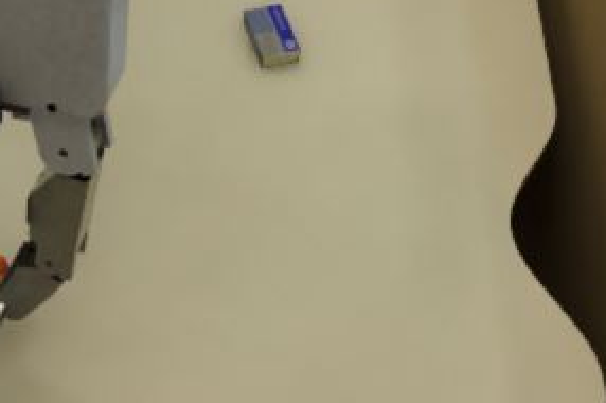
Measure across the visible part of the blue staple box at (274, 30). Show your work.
True size ~ 3.5 cm
Opposite edges: (250, 41), (289, 24)
Apparent size = sqrt((289 - 250)**2 + (41 - 24)**2) = 43 px
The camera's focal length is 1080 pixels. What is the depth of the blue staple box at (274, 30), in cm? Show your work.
Distance = focal length * true size / apparent size = 1080 * 3.5 / 43 = 87.9 cm
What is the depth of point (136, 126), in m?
0.851
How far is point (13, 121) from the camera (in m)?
0.854
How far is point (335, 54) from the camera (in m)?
0.890
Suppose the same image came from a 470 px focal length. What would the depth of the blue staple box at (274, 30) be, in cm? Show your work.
Distance = focal length * true size / apparent size = 470 * 3.5 / 43 = 38.3 cm
